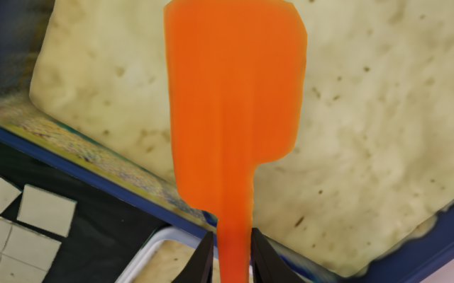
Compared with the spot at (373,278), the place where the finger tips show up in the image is higher.
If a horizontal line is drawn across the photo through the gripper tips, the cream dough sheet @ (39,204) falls above it.
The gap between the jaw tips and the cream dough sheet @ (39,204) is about 0.222 meters.
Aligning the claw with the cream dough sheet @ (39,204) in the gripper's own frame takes 0.197 meters left and 0.048 meters down.
